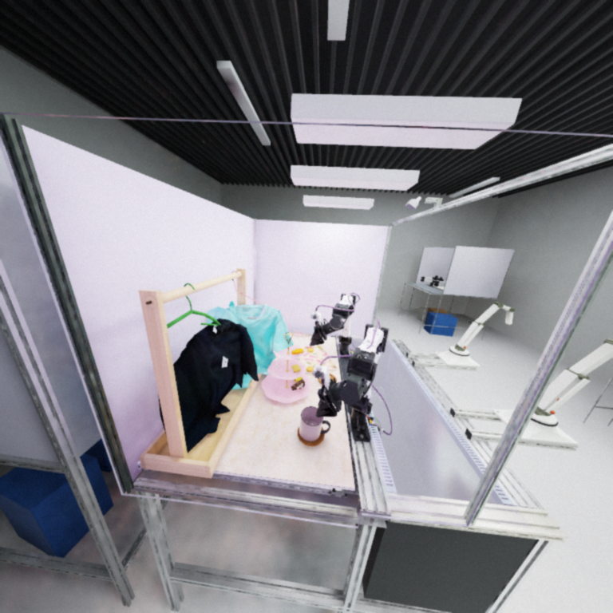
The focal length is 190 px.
- Need to know the nearer one: the grey mug at x=306, y=419 or the wooden clothes rack at x=163, y=456.
- The wooden clothes rack.
- Tell me the distance from the viewpoint to the spot at pixel x=367, y=143. Measure in metres.
- 0.508 m.
- Is the spot at pixel x=279, y=226 nearer the camera than the spot at pixel x=383, y=173, or is it the reverse?
- The spot at pixel x=383, y=173.
- Based on this photo, what's the distance between the spot at pixel x=383, y=173 and the black garment at x=215, y=368? Measure in metres.
- 1.030 m.
